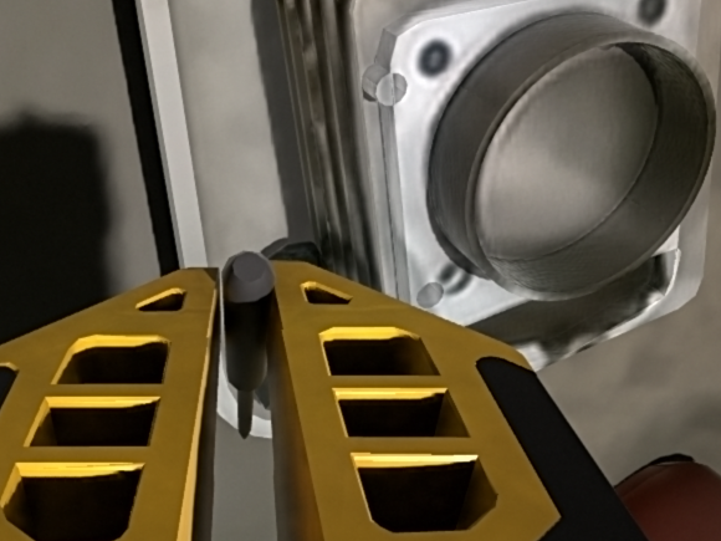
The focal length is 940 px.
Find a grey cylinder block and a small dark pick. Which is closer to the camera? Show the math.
Grey cylinder block: pixel (538, 173), depth ≈ 24.9 cm
Small dark pick: pixel (251, 272), depth ≈ 11.3 cm
Comparison: 11.3 < 24.9
Closer to the camera: small dark pick
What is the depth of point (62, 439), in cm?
9.6
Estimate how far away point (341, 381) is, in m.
0.094
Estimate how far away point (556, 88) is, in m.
0.239
